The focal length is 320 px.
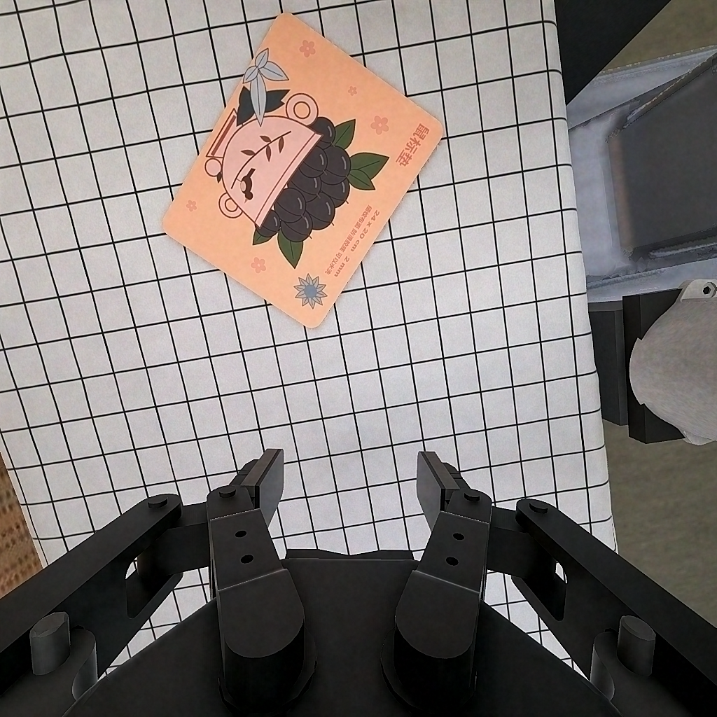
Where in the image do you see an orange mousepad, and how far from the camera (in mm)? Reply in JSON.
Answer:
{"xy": [281, 220], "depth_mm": 356}

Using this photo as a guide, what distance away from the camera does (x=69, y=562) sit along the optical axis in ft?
0.234

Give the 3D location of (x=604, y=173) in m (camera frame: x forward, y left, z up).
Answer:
(0.505, -0.383, 0.287)

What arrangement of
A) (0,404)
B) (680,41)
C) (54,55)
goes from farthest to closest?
(680,41) > (0,404) > (54,55)

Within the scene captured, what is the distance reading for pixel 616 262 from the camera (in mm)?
521

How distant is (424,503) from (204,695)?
99 millimetres

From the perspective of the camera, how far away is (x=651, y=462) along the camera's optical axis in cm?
118.3

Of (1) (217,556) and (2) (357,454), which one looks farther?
(2) (357,454)

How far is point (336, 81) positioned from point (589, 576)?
438 millimetres

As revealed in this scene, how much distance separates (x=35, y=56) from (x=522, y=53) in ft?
1.669

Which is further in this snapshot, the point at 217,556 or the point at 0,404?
the point at 0,404

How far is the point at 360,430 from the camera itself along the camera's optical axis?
390 millimetres

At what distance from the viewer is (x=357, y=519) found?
0.403 m

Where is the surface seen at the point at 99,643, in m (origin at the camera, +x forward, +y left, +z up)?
(0.070, 0.056, -0.062)

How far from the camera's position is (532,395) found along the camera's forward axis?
0.386m

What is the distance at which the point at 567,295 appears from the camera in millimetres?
372

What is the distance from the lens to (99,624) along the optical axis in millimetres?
70

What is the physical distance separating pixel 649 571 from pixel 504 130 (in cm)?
167.9
